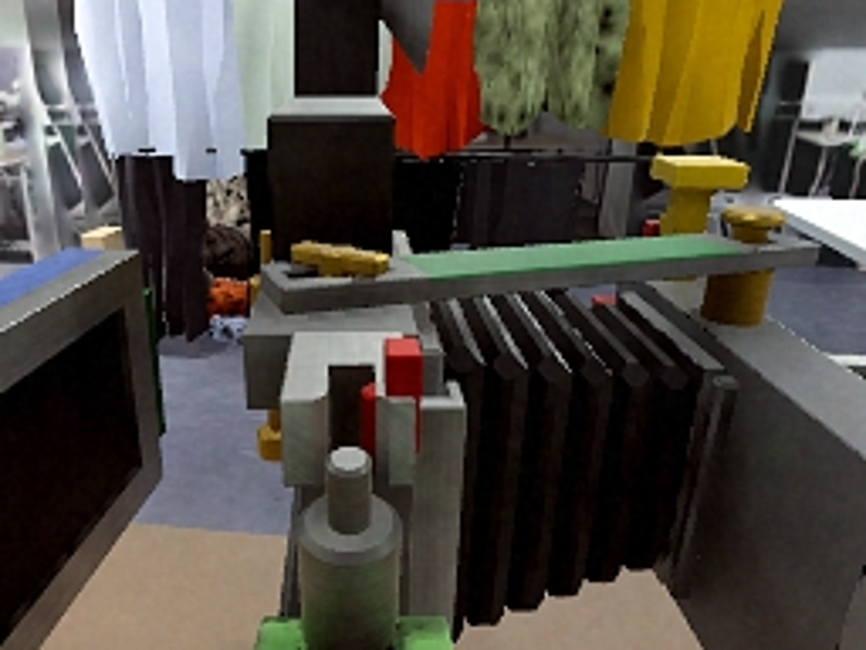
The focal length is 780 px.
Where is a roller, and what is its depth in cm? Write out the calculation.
Pixel: (360, 556)
Edge pixels: (301, 626), (395, 626)
Size in pixels = 395 - 301 = 94 px
True size: about 1.1 cm
Distance = focal length * true size / size in pixels = 780 * 1.1 / 94 = 9.1 cm
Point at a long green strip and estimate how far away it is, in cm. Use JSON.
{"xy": [718, 252], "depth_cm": 13.5}
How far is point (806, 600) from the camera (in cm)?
11.2
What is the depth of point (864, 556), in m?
0.099
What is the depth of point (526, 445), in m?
0.135
